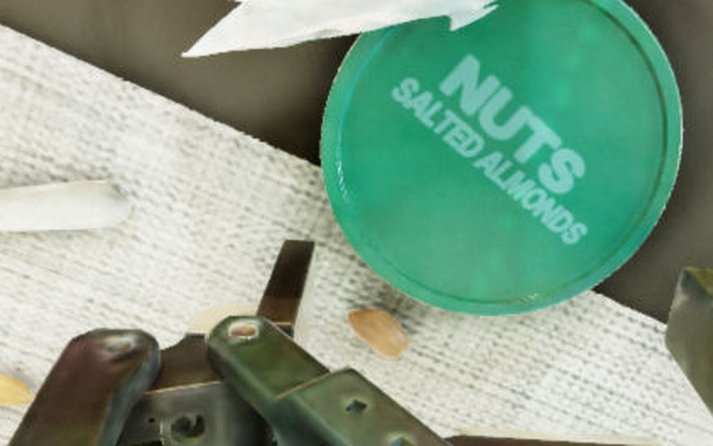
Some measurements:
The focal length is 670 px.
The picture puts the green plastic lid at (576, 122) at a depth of 157 millimetres.
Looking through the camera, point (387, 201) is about 165 millimetres away.
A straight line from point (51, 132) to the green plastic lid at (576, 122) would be 127 millimetres long.
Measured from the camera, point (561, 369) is 189 millimetres away.
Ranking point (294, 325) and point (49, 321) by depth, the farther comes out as point (49, 321).
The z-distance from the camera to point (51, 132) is 169 millimetres.
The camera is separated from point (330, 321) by 186 millimetres.
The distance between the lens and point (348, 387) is 94 millimetres.
